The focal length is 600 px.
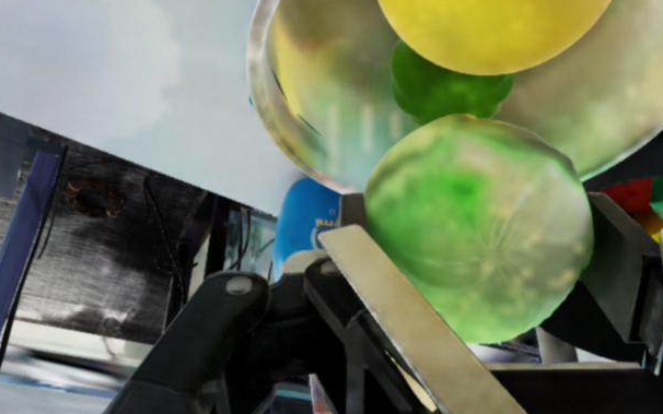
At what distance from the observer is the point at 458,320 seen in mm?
142

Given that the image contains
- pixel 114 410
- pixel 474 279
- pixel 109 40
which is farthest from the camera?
pixel 109 40

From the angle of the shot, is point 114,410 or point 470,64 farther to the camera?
point 470,64

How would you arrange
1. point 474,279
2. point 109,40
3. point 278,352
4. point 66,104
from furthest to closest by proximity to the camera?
point 66,104 > point 109,40 > point 474,279 > point 278,352

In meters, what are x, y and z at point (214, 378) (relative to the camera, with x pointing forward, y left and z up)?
(0.096, 0.019, -0.028)

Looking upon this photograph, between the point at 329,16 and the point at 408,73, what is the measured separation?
3.9 cm

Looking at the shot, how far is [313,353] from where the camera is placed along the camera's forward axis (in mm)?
118

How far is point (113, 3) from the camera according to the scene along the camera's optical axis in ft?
0.797

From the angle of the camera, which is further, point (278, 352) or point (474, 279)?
point (474, 279)

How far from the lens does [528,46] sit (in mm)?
144

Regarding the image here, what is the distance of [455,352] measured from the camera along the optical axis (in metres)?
0.083

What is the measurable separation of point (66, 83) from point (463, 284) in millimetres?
224

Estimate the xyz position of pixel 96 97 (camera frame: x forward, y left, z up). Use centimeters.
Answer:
(28.7, 11.3, 5.3)

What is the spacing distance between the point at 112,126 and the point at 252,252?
168.5 centimetres

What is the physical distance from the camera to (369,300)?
95 millimetres

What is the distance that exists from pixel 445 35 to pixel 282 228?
0.186m

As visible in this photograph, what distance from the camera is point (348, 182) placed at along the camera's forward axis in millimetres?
203

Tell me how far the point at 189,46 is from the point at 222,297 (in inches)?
7.01

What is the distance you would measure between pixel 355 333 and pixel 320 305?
0.016 metres

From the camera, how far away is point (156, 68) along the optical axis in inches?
10.68

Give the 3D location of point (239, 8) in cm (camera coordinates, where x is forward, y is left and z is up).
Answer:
(24.5, 3.8, 8.2)

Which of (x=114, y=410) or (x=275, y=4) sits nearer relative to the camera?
(x=114, y=410)

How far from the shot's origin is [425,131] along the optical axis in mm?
152
